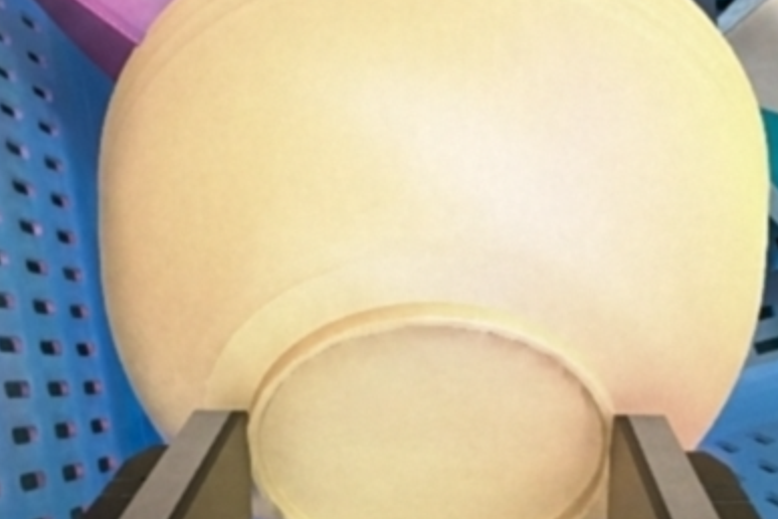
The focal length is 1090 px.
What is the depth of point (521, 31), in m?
0.15
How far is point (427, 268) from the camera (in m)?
0.14
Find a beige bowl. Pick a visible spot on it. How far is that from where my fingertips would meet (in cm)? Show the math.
Where the fingertips would meet: at (429, 492), depth ≈ 14.6 cm
Beige bowl: at (364, 115), depth ≈ 13.9 cm
Forward = object depth − fingertip depth = 13.9 − 14.6 = -0.7 cm
Right of the fingertips ≈ -0.8 cm
Down from the fingertips ≈ -5.0 cm
Total distance = √(forward² + right² + down²) = √((-0.7)² + (-0.8)² + (-5.0)²) = 5.1 cm
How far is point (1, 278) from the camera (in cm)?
17.7
